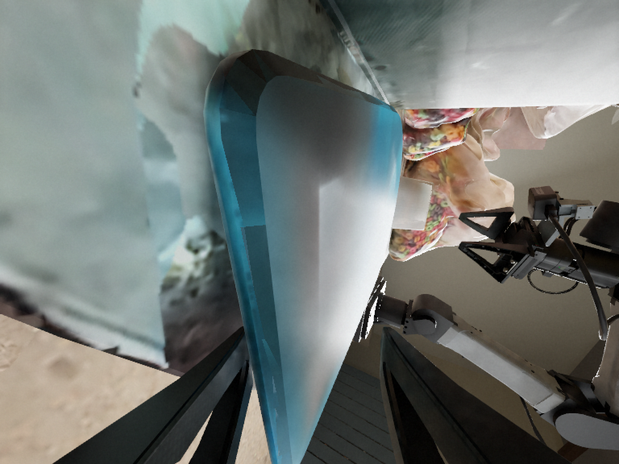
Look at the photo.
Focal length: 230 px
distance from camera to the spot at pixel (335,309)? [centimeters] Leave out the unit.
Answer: 10.2
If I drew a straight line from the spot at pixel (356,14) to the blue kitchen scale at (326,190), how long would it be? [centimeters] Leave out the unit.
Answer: 12.0
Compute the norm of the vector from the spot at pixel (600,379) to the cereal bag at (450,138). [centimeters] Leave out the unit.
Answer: 48.5
